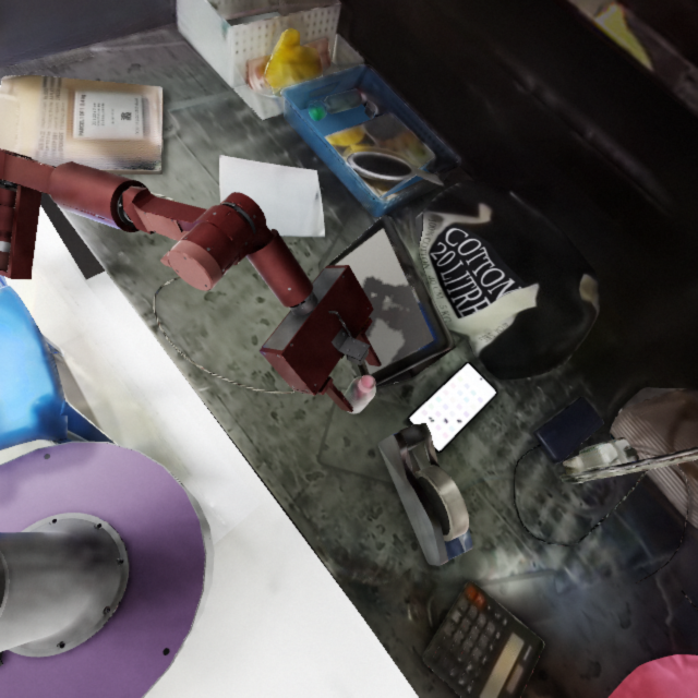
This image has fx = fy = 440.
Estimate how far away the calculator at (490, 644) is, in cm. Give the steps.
Real size ≈ 13.0 cm
Endpoints: (452, 689), (514, 616)
Apparent size = √((514 - 452)² + (689 - 616)²) = 96 px
Distance from the camera = focal length × real size / apparent size = 440 × 13.0 / 96 = 59.6 cm
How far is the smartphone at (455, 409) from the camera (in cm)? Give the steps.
Real size ≈ 8.0 cm
Endpoints: (436, 390), (470, 424)
Apparent size = √((470 - 436)² + (424 - 390)²) = 48 px
Distance from the camera = focal length × real size / apparent size = 440 × 8.0 / 48 = 73.3 cm
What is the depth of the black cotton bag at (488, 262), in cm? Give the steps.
Real size ≈ 38.1 cm
Endpoints: (430, 201), (575, 352)
Apparent size = √((575 - 430)² + (352 - 201)²) = 209 px
Distance from the camera = focal length × real size / apparent size = 440 × 38.1 / 209 = 80.2 cm
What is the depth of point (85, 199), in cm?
50.3
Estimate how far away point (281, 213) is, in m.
0.856
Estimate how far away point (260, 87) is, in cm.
96.8
